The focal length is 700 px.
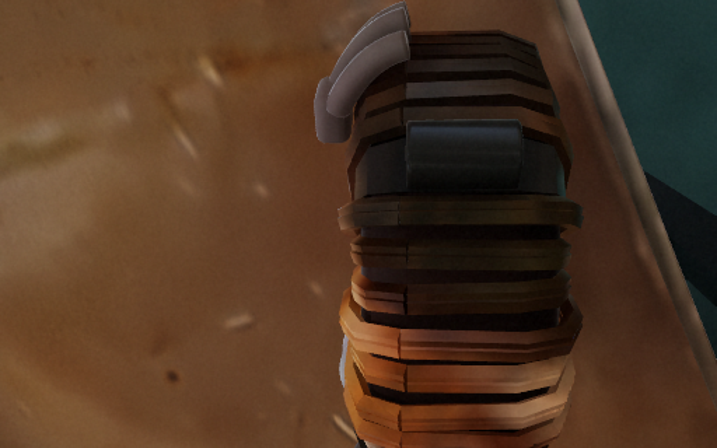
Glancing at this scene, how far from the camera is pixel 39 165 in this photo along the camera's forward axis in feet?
0.822

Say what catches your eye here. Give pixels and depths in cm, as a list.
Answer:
- toroid (468,247): 12.8 cm

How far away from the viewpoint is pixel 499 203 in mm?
126

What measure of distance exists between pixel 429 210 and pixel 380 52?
1.39 inches

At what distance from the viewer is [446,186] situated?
0.425 feet

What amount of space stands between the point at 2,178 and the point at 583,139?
20.4 centimetres

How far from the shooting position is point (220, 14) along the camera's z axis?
23.2 centimetres

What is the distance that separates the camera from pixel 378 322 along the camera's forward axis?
13.4cm

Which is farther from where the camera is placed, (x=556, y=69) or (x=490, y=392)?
(x=556, y=69)

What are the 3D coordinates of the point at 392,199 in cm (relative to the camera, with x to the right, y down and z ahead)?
(0.6, -0.5, 12.9)

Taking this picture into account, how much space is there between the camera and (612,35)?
931 mm

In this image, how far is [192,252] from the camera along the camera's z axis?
25.5cm

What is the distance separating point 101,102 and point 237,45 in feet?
0.172

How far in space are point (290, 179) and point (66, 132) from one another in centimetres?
8.1

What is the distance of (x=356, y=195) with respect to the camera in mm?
141

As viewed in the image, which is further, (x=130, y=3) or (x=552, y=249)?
(x=130, y=3)

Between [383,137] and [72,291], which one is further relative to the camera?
[72,291]

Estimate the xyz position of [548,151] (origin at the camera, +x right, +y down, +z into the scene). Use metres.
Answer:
(0.036, -0.014, 0.134)
